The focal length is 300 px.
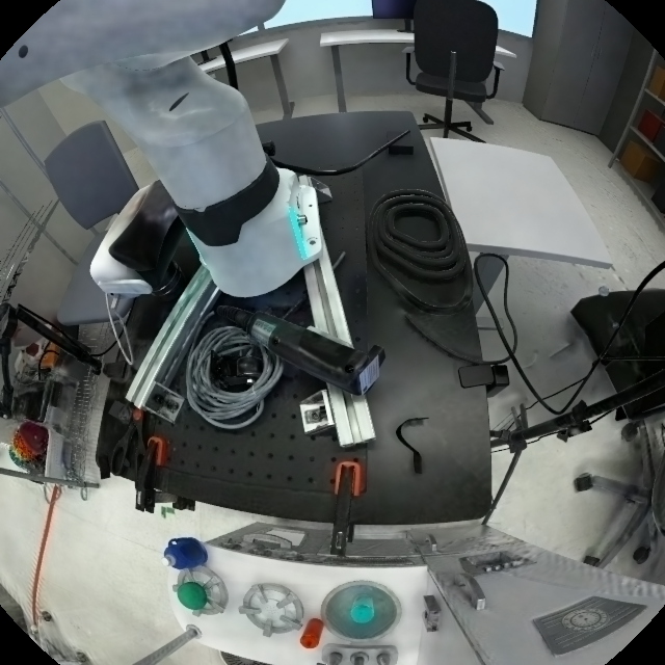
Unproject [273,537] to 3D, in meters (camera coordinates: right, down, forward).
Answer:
(-0.143, 0.498, 0.591)

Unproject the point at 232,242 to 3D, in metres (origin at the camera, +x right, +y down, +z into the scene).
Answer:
(-0.107, -0.095, 0.293)

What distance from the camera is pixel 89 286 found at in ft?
2.816

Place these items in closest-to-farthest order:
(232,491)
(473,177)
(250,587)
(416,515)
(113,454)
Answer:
(416,515), (232,491), (113,454), (250,587), (473,177)

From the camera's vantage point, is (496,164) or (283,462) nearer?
(283,462)

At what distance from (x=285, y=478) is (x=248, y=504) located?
64mm

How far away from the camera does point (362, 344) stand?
0.379 metres

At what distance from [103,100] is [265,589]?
78.3 centimetres

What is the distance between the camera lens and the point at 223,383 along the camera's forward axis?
344mm

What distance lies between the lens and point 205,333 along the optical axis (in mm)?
418

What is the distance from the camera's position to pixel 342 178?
0.542 metres

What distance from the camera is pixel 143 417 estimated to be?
37.2 centimetres

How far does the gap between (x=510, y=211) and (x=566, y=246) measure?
6.02 inches

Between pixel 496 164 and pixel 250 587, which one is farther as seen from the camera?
pixel 496 164

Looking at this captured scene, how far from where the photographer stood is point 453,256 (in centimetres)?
40.5

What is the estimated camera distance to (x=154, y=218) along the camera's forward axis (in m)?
0.326

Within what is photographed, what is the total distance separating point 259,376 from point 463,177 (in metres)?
0.654
